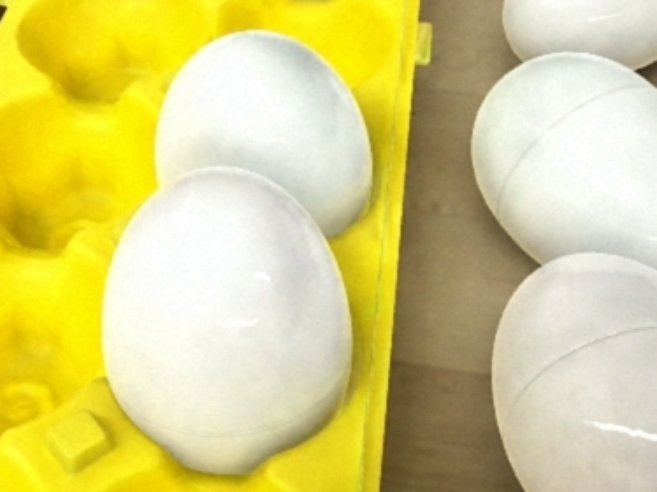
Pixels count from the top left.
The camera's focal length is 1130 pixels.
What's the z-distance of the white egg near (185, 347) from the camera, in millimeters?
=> 182mm
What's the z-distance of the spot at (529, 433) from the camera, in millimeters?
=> 199mm
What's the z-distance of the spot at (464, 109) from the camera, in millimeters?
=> 303mm
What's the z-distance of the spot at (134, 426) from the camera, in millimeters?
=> 195mm
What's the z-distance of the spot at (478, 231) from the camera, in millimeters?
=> 272mm
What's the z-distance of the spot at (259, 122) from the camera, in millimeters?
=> 206mm
